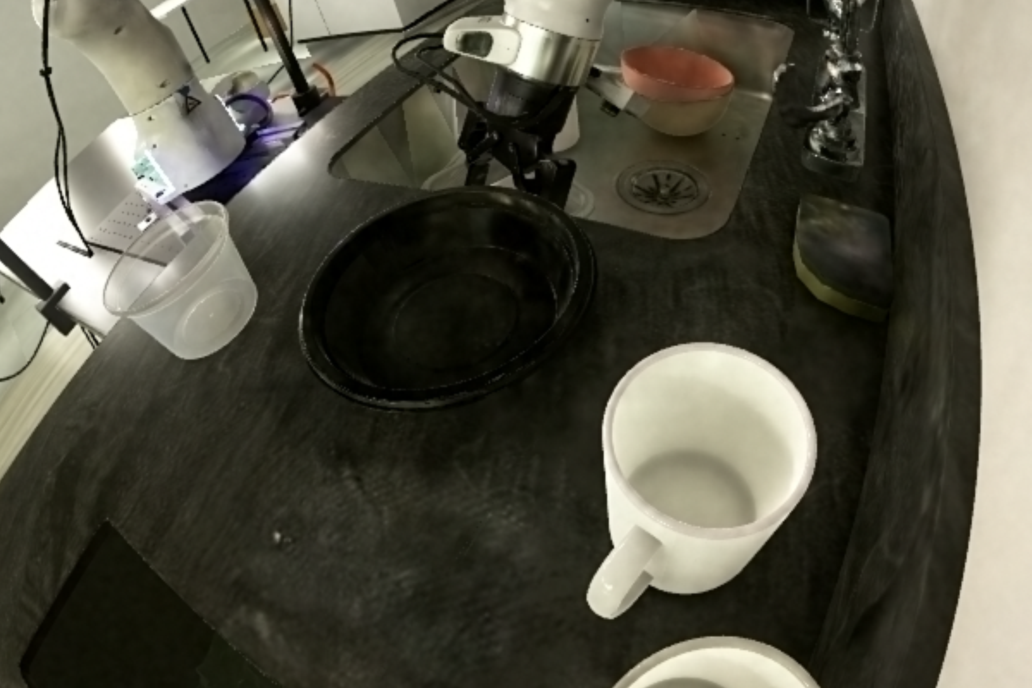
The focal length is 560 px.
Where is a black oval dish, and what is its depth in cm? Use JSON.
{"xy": [482, 277], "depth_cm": 36.8}
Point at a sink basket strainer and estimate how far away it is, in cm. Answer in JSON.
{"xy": [675, 183], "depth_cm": 62.3}
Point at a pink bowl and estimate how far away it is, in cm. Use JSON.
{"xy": [692, 67], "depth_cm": 62.9}
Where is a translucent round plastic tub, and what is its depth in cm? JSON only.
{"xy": [172, 269], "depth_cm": 42.2}
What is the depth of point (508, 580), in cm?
26.3
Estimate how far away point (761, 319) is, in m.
0.303
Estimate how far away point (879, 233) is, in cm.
29.1
